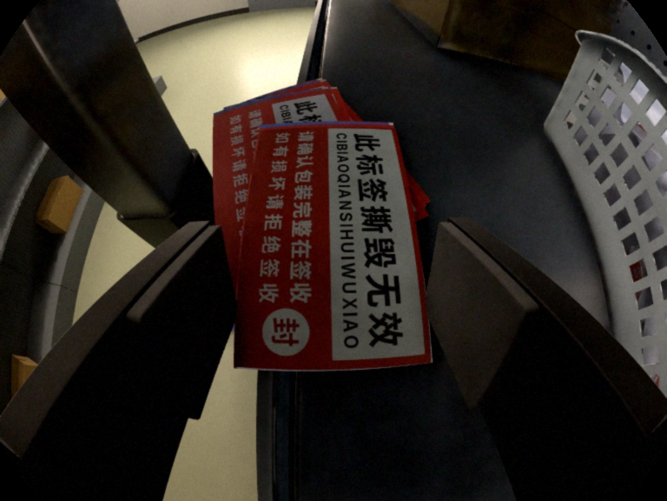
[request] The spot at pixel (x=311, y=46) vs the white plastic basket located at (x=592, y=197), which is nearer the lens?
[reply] the white plastic basket located at (x=592, y=197)
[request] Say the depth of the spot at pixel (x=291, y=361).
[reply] 6.5 centimetres
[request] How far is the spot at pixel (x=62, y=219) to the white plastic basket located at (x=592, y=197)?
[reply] 206.7 centimetres
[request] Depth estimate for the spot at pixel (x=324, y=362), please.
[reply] 6.5 centimetres
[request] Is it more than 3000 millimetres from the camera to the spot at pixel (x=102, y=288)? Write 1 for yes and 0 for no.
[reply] 0
